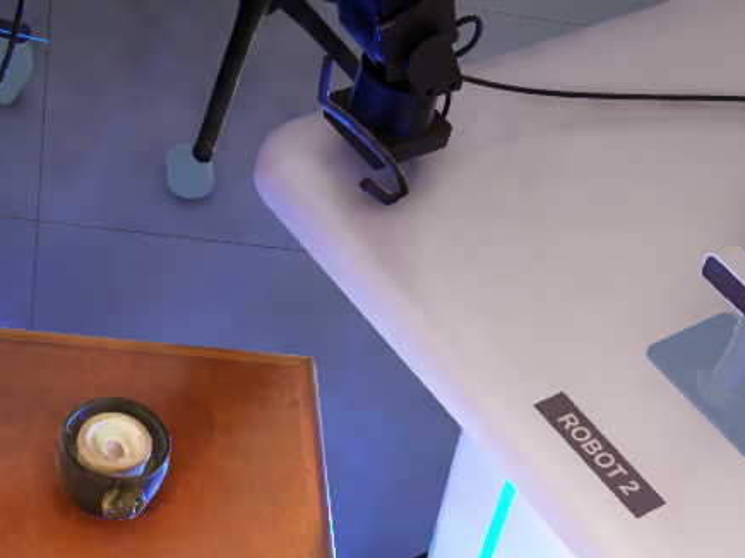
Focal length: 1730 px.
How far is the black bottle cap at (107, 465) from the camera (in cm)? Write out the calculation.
Physical size ≈ 6.9 cm
Edge pixels: (91, 514), (130, 398)
Size in pixels = √((130 - 91)² + (514 - 398)²) = 122 px
Depth = focal length · physical size / size in pixels = 1730 · 6.9 / 122 = 97.8 cm
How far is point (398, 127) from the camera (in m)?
1.23
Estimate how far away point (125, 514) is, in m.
0.95
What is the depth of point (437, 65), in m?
1.17
